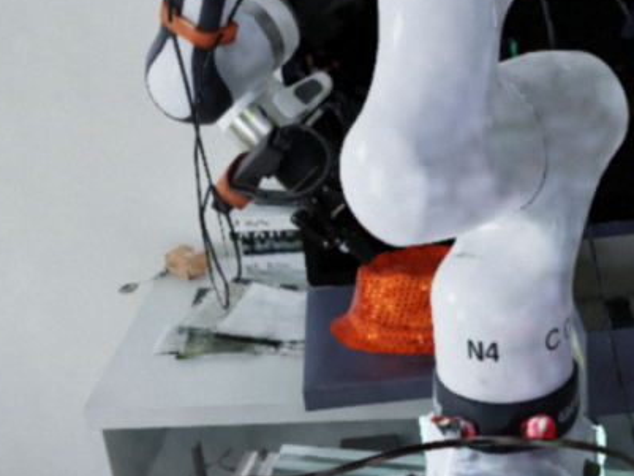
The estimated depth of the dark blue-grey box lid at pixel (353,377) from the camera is 1.3 m.
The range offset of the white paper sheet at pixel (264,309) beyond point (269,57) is 0.5 m.
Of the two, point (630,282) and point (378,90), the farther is point (630,282).
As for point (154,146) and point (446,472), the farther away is point (154,146).
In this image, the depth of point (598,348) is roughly 1.3 m.
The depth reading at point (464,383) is 0.8 m.
